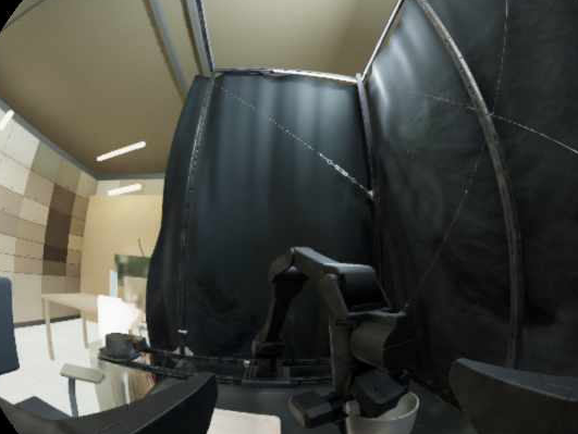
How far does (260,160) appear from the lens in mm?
1021

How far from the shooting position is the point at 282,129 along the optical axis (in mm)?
1036

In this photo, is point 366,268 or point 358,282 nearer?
point 358,282

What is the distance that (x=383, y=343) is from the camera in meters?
0.212

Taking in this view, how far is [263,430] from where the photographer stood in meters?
0.364

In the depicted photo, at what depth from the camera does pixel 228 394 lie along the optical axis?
520 mm

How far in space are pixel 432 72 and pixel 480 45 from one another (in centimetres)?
22.0

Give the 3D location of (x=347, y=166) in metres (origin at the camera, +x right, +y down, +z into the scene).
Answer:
(0.248, -0.213, 1.007)

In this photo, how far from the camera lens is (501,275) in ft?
1.138

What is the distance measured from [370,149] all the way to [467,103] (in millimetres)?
521

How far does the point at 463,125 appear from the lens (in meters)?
0.453

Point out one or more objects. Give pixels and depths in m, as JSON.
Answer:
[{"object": "white tray", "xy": [255, 430], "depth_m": 0.362}]

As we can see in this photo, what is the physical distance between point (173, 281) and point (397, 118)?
104.5cm

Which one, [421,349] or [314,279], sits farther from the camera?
[421,349]

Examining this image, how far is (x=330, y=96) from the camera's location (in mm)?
1107

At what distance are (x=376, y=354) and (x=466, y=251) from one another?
39.8 centimetres

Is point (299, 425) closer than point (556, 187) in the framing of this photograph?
No

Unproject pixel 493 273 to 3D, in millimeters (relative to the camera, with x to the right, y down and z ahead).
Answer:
(416, 116, 368)
